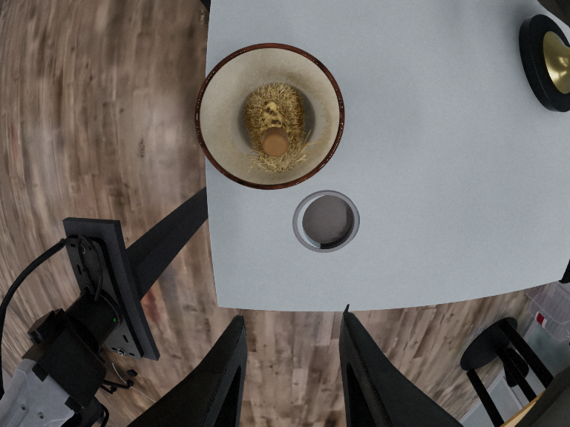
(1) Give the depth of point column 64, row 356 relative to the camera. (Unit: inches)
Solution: 5.8 in
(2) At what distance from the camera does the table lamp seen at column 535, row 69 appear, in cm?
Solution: 15.5 cm
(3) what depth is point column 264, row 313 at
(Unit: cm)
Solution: 123.0 cm
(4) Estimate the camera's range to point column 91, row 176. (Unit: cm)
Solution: 101.0 cm
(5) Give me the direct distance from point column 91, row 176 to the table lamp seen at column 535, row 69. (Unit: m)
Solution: 1.506 m
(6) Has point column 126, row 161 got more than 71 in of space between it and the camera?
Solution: no
